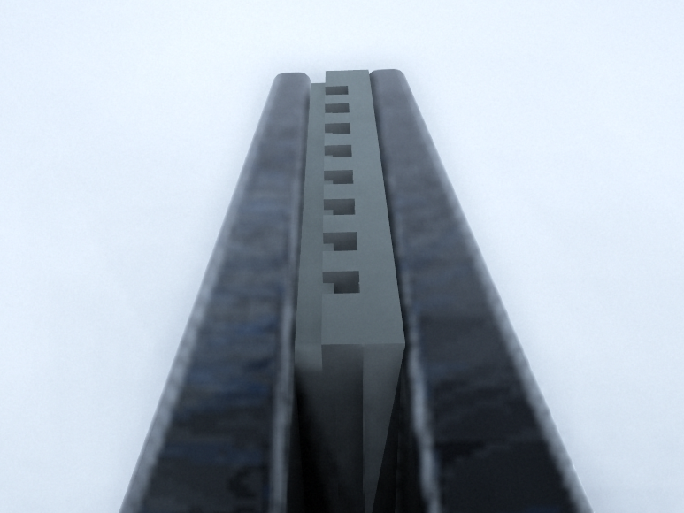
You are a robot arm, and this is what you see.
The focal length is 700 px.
Determine whether point 57,502 or point 231,240 is closer to the camera.
1) point 57,502
2) point 231,240
Answer: 2)
Under 0.2 metres from the camera, point 127,235?
1) No
2) Yes
Answer: 2)
Checking: how far is point 127,235 from point 520,245?
1) 0.02 metres
2) 0.04 metres
Answer: 2)
At what distance from the camera does point 604,415 appear?
1) 0.04 metres
2) 0.02 metres
3) 0.07 metres
Answer: 3)
Where along the depth axis is point 520,245, counting from the camera?
1) 0.04 metres
2) 0.08 metres
Answer: 2)
If you measured straight from point 449,231 to point 132,380 with a ruler, what would you get?
1) 0.09 metres
2) 0.02 metres
3) 0.01 metres
4) 0.05 metres
Answer: 4)
